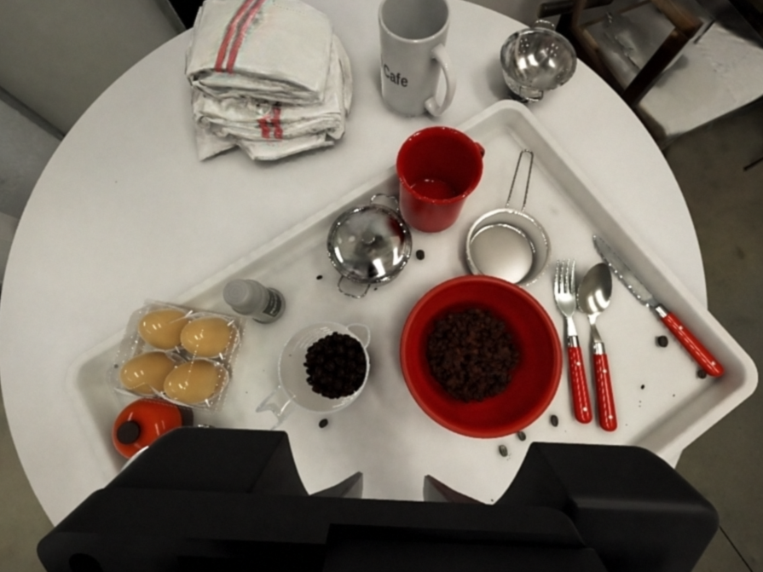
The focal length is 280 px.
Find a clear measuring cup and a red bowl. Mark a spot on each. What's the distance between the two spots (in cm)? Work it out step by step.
Clear measuring cup: at (287, 395), depth ≈ 24.6 cm
Red bowl: at (524, 330), depth ≈ 31.2 cm
Offset in the image plane ≈ 24.8 cm
Depth offset = 31.2 − 24.6 = 6.6 cm
Total distance = √(offset in the image plane² + depth offset²) = √(24.8² + 6.6²) = 25.7 cm
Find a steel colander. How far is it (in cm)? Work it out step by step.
Pixel: (538, 46)
Opposite edges: (505, 81), (566, 39)
Apparent span = √((566 − 505)² + (81 − 39)²) = 74 px
Real span ≈ 9.7 cm
Depth = focal length × real span / apparent span = 280 × 9.7 / 74 = 36.7 cm
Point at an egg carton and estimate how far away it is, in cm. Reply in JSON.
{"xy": [176, 372], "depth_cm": 26.5}
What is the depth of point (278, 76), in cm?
31.4
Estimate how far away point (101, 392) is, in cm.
32.2
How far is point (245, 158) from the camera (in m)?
0.39
